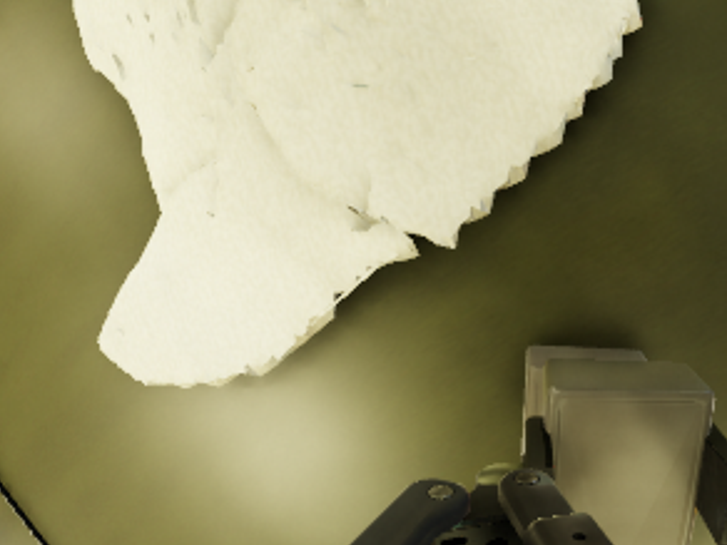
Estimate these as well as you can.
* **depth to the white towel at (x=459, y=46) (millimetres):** 176
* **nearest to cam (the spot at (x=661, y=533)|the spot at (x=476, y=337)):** spot at (x=661, y=533)
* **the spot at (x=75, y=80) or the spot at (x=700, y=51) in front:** spot at (x=700, y=51)
